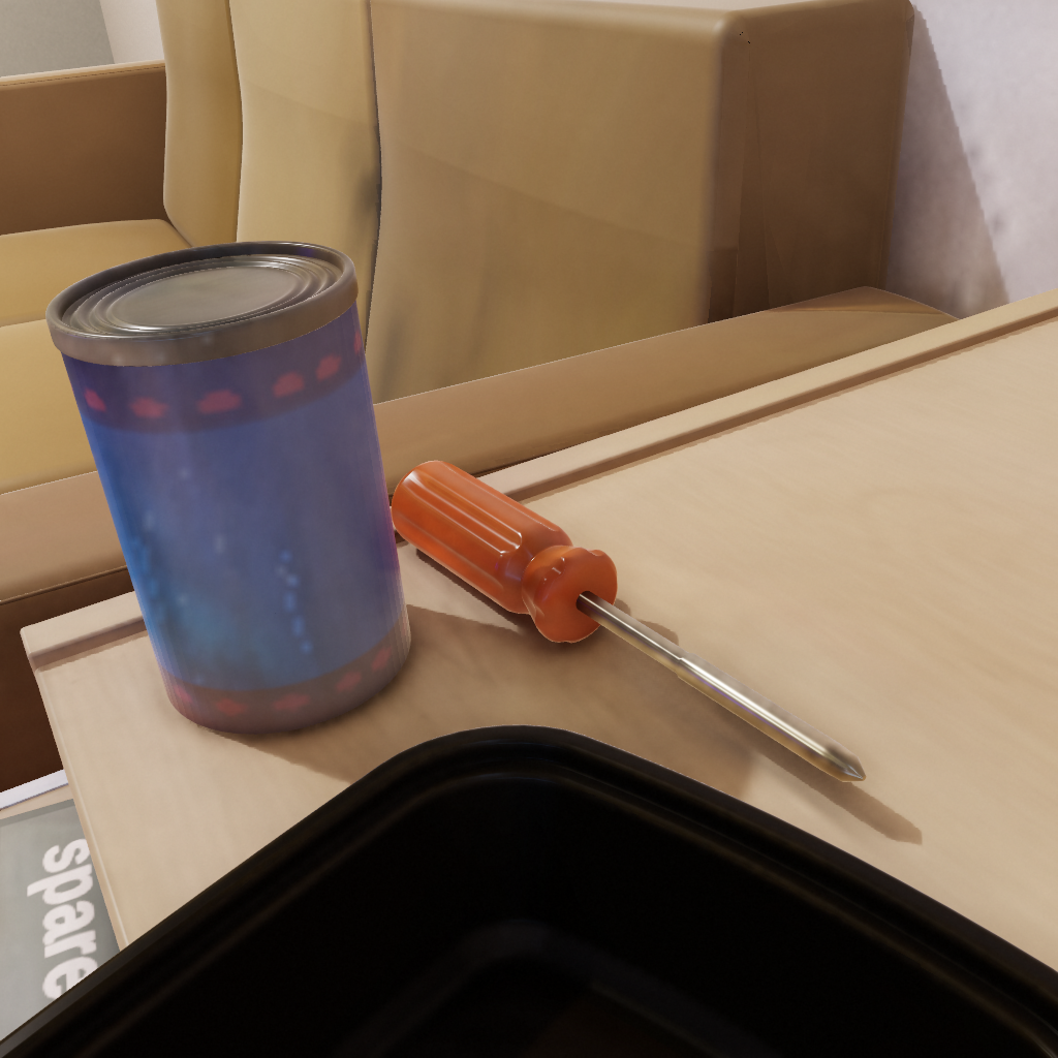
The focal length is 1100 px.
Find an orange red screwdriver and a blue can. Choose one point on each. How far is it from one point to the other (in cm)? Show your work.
Orange red screwdriver: at (535, 576), depth ≈ 31.6 cm
Blue can: at (240, 484), depth ≈ 26.2 cm
Difference in the image plane ≈ 7.5 cm
Depth difference = 31.6 − 26.2 = 5.4 cm
Total distance = √(difference in the image plane² + depth difference²) = √(7.5² + 5.4²) = 9.2 cm
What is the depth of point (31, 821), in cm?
32.1
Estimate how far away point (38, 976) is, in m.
0.271
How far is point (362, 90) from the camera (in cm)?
111.6
